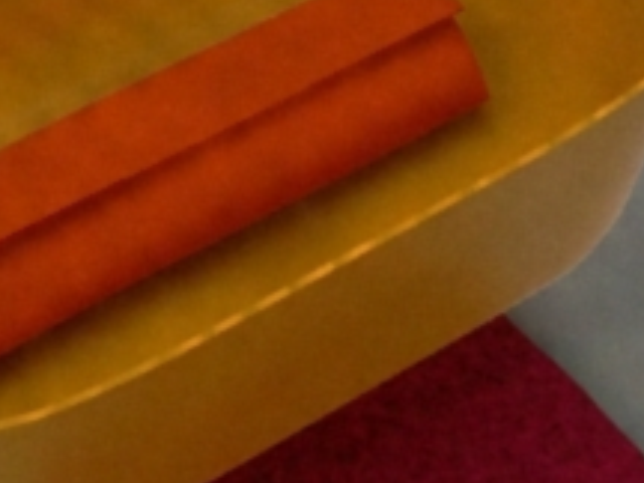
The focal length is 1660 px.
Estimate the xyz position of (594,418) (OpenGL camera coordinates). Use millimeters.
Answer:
(91, -59, -578)

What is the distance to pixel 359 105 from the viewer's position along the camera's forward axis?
0.53m

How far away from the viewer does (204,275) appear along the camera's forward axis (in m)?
0.53

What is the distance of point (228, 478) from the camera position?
22.09 inches

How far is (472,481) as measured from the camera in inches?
22.19

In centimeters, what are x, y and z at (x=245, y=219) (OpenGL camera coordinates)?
(-2.4, 0.7, -52.3)

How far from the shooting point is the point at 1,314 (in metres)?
0.49

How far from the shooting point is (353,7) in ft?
1.78

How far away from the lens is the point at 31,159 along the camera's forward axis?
50.7 centimetres

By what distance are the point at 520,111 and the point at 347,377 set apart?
14.5cm

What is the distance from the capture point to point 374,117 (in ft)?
1.74

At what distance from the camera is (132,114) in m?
0.52

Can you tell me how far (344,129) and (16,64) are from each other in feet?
0.41

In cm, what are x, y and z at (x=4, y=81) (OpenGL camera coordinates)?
(-11.1, 5.6, -57.1)
